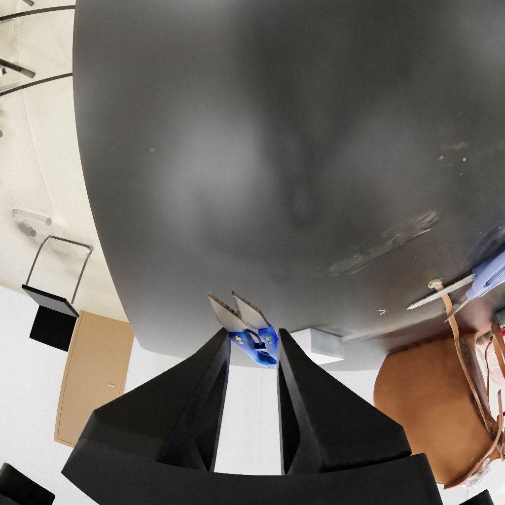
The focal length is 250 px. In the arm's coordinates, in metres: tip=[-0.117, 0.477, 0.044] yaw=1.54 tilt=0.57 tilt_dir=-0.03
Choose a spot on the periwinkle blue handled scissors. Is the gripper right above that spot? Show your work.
Periwinkle blue handled scissors: pixel (497, 266)
Going straight down, the gripper lands at: (258, 225)
Offset right in the picture ~ 0.195 m
Offset up in the picture ~ -0.005 m
Picture right, in the arm's axes = (cos(yaw), sin(yaw)) = (cos(1.54), sin(1.54)) = (0.031, 1.000)
Picture up, in the arm's axes = (-sin(yaw), cos(yaw)) = (-1.000, 0.031)
Move = offset right * picture right + offset up * picture up = 0.195 * (0.031, 1.000) + (-0.005) * (-1.000, 0.031) = (0.011, 0.195) m
Target = tip + move = (-0.117, 0.477) + (0.011, 0.195) = (-0.106, 0.672) m
Length of the move = sqrt(0.011**2 + 0.195**2) = 0.195 m
Lined up (within 0.02 m)? 0.195 >= 0.02, so no
